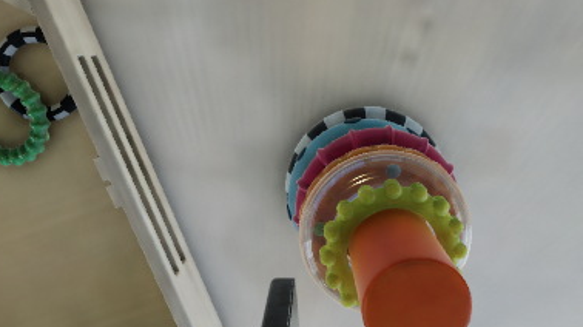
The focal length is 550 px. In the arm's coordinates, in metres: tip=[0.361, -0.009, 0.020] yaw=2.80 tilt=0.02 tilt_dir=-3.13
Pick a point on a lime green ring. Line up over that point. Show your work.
Lime green ring: at (355, 215)
Going straight down, the gripper lands at: (397, 206)
Offset right in the image ≈ -0.019 m
Offset up in the image ≈ -0.003 m
Image right, in the arm's axes = (cos(yaw), sin(yaw)) = (cos(2.80), sin(2.80)) = (-0.942, 0.335)
Image up, in the arm's axes = (-sin(yaw), cos(yaw)) = (-0.335, -0.942)
Move = offset right × image right + offset up × image up = -0.019 × (-0.942, 0.335) + (-0.003) × (-0.335, -0.942) = (0.019, -0.004) m
New position = tip + move = (0.361, -0.009) + (0.019, -0.004) = (0.380, -0.013) m
Distance to move = √(0.019² + (-0.004)²) = 0.019 m
Already lined up (within 0.02 m)? 0.019 < 0.02, so yes
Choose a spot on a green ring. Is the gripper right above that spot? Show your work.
Green ring: at (13, 84)
Going straight down, the gripper lands at: (397, 206)
Offset right in the image ≈ -0.221 m
Offset up in the image ≈ 0.060 m
Image right, in the arm's axes = (cos(yaw), sin(yaw)) = (cos(2.80), sin(2.80)) = (-0.942, 0.335)
Image up, in the arm's axes = (-sin(yaw), cos(yaw)) = (-0.335, -0.942)
Move = offset right × image right + offset up × image up = -0.221 × (-0.942, 0.335) + 0.060 × (-0.335, -0.942) = (0.188, -0.131) m
New position = tip + move = (0.361, -0.009) + (0.188, -0.131) = (0.549, -0.140) m
Distance to move = √(0.188² + (-0.131)²) = 0.229 m
Lined up (within 0.02 m)? 0.229 ≥ 0.02, so no
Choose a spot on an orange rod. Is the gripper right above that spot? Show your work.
Orange rod: at (403, 320)
Going straight down, the gripper lands at: (397, 206)
Offset right in the image ≈ -0.007 m
Offset up in the image ≈ -0.024 m
Image right, in the arm's axes = (cos(yaw), sin(yaw)) = (cos(2.80), sin(2.80)) = (-0.942, 0.335)
Image up, in the arm's axes = (-sin(yaw), cos(yaw)) = (-0.335, -0.942)
Move = offset right × image right + offset up × image up = -0.007 × (-0.942, 0.335) + (-0.024) × (-0.335, -0.942) = (0.015, 0.020) m
New position = tip + move = (0.361, -0.009) + (0.015, 0.020) = (0.376, 0.011) m
Distance to move = √(0.015² + 0.020²) = 0.025 m
Lined up (within 0.02 m)? 0.025 ≥ 0.02, so no
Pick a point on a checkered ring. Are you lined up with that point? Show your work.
Checkered ring: at (33, 33)
Going straight down, the gripper lands at: (397, 206)
Offset right in the image ≈ -0.207 m
Offset up in the image ≈ 0.091 m
Image right, in the arm's axes = (cos(yaw), sin(yaw)) = (cos(2.80), sin(2.80)) = (-0.942, 0.335)
Image up, in the arm's axes = (-sin(yaw), cos(yaw)) = (-0.335, -0.942)
Move = offset right × image right + offset up × image up = -0.207 × (-0.942, 0.335) + 0.091 × (-0.335, -0.942) = (0.165, -0.155) m
New position = tip + move = (0.361, -0.009) + (0.165, -0.155) = (0.526, -0.164) m
Distance to move = √(0.165² + (-0.155)²) = 0.226 m
Lined up (within 0.02 m)? 0.226 ≥ 0.02, so no
